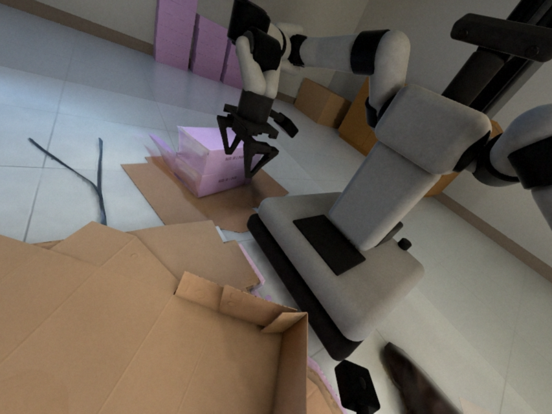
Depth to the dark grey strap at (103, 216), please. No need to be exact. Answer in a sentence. Relative to the camera, the dark grey strap at (103, 216) sits at a depth of 0.63 meters.
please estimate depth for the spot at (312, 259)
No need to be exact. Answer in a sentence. The camera is separated from the spot at (312, 259) by 0.55 meters.
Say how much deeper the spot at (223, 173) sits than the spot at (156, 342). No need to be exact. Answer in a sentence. The distance from the camera to the spot at (223, 173) exceeds that to the spot at (156, 342) by 0.48 meters.
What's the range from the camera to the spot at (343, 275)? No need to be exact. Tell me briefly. The spot at (343, 275) sits 0.53 meters from the camera.
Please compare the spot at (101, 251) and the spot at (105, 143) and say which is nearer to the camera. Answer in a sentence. In the comparison between the spot at (101, 251) and the spot at (105, 143), the closer to the camera is the spot at (101, 251).
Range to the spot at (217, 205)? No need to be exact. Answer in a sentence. The range from the camera to the spot at (217, 205) is 0.85 meters.
